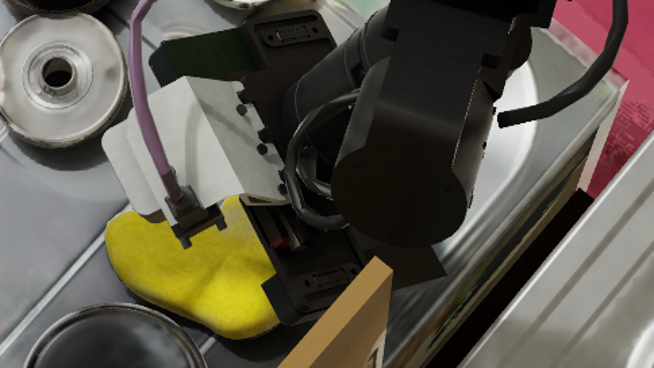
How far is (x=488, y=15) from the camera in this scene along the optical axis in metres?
1.26

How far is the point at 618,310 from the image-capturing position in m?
1.49

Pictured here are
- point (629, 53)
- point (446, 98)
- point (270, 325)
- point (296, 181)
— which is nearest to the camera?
point (446, 98)

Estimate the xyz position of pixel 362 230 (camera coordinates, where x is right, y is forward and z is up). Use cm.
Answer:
(1.5, 126.2, -1.9)

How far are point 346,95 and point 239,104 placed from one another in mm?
52

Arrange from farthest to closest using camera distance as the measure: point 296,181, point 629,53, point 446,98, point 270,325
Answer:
point 629,53 → point 270,325 → point 296,181 → point 446,98

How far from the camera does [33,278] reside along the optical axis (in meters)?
1.49

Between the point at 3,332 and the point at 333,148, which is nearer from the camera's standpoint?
the point at 333,148

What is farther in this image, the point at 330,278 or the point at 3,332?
the point at 3,332

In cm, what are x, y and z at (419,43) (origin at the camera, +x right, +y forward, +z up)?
(3.7, 124.5, 5.6)

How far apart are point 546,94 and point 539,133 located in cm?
2.1

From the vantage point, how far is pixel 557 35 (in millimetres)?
1558

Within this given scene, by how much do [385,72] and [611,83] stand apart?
0.28 m

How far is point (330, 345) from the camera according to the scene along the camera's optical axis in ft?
3.84

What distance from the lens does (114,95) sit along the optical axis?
150.2cm

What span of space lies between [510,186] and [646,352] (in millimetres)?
105

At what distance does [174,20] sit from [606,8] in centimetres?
94.3

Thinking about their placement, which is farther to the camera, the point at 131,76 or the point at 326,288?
the point at 326,288

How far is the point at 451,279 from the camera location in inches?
58.61

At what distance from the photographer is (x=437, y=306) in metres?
1.49

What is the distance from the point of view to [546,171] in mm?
1507

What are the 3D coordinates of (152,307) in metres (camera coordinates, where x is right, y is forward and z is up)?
(-0.084, 1.489, -0.060)

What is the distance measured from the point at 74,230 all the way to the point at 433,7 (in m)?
0.30
